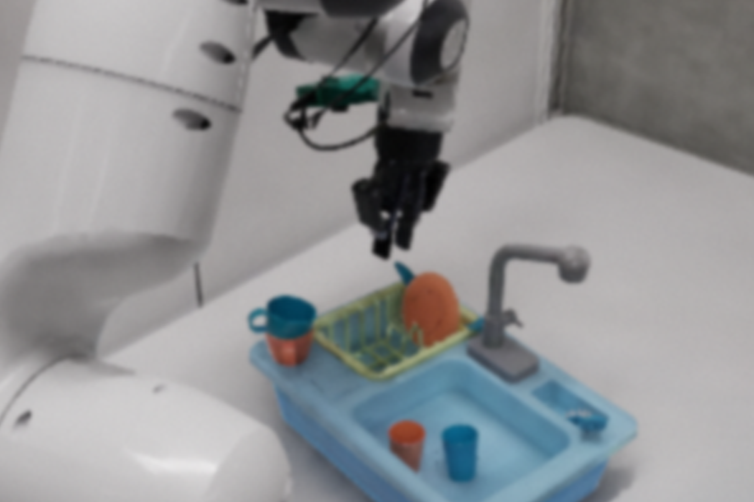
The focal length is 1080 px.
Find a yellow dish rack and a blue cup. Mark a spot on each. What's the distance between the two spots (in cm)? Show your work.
Yellow dish rack: pixel (319, 337), depth ≈ 128.0 cm
Blue cup: pixel (296, 324), depth ≈ 120.4 cm
Offset across the image ≈ 2.6 cm
Depth offset = 128.0 - 120.4 = 7.6 cm
Distance = √(offset across the image² + depth offset²) = √(2.6² + 7.6²) = 8.0 cm
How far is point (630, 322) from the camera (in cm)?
151.8
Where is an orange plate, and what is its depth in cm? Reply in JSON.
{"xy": [426, 304], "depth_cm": 133.5}
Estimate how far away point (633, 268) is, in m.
1.639
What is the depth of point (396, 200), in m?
1.160
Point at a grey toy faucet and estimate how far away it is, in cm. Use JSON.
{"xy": [513, 370], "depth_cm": 122.8}
